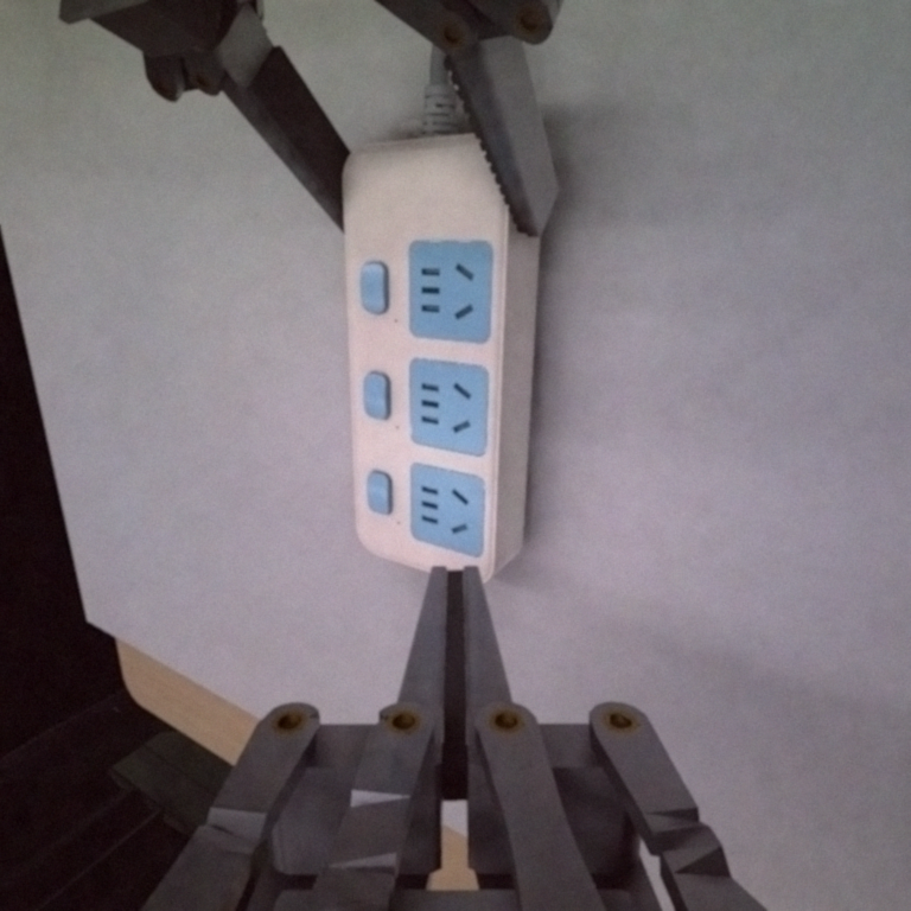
The planar move that aligns the end effector with the white power strip @ (441, 435) is 0.5 cm to the left and 3.4 cm up.
The planar move that aligns the end effector with the spot at pixel (57, 81) is 23.6 cm to the left and 20.8 cm up.
The planar move that aligns the end effector with the spot at pixel (650, 48) is 6.2 cm to the right and 16.2 cm up.
Seen from the camera, the white power strip @ (441, 435) lies at a depth of 23.1 cm.
